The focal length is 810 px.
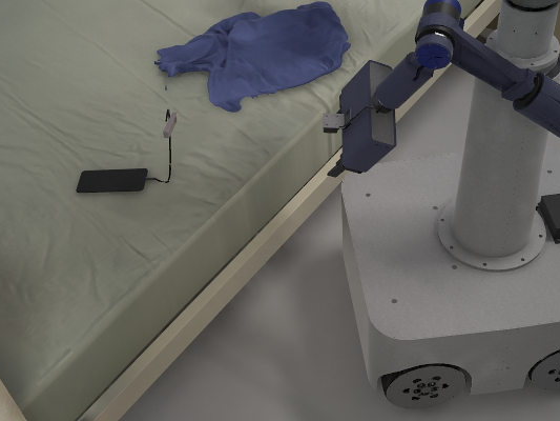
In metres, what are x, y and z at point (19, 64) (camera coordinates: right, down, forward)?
(-0.711, -0.397, 2.212)

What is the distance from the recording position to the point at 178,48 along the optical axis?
2181mm

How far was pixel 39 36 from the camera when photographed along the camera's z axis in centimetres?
229.8

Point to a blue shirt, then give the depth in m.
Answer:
(271, 52), 2.148 m

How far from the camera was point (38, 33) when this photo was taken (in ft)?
7.58

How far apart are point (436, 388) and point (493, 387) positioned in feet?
0.44

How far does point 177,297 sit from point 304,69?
0.68 metres

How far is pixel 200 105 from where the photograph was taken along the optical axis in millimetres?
2036

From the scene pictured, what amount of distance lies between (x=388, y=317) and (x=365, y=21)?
878 mm

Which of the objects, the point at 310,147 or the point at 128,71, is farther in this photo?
the point at 128,71

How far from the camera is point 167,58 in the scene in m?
2.17

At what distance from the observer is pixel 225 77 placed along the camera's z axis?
208.4cm

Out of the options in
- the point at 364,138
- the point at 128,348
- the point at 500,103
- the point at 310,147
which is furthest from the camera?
the point at 310,147

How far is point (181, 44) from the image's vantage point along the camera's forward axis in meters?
2.22

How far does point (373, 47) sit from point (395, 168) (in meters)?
0.33

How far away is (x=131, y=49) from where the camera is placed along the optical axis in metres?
2.22

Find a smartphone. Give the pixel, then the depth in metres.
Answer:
[135,184], 1.848 metres

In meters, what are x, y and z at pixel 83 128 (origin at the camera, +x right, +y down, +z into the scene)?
(-0.487, -0.202, 2.009)

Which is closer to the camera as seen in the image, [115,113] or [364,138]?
[364,138]
